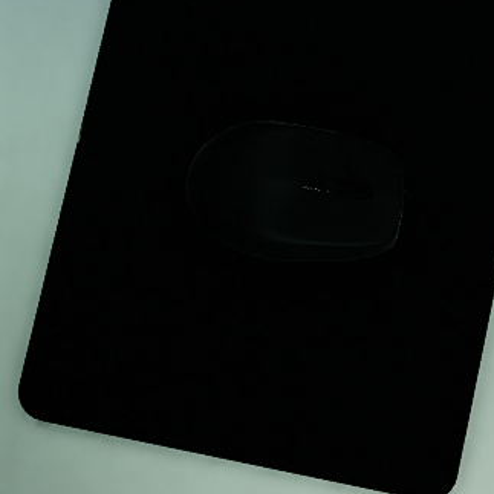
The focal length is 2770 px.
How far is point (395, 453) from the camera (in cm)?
127.2
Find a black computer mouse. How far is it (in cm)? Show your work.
Position in the image: (230, 181)
Opposite edges: (186, 191), (403, 191)
Apparent size = 403 - 186 = 217 px
Physical size ~ 9.9 cm
Distance from the camera = focal length * physical size / apparent size = 2770 * 9.9 / 217 = 126.4 cm
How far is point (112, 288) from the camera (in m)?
1.276
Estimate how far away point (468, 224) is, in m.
1.298
